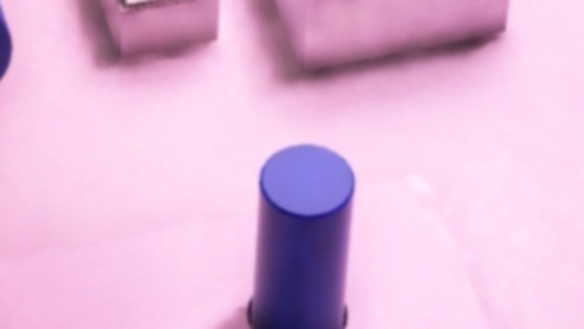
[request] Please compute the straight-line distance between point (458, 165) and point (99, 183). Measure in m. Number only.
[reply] 0.064
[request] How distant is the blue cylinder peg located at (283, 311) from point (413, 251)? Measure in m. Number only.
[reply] 0.033
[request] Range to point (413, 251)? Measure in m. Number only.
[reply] 0.693
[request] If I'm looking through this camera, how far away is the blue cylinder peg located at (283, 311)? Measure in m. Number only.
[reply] 0.671
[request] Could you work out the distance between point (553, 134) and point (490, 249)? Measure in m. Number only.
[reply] 0.029
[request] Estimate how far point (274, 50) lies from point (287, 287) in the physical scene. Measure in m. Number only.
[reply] 0.083
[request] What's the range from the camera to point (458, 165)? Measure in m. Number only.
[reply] 0.723
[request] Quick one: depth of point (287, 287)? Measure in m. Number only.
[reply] 0.666
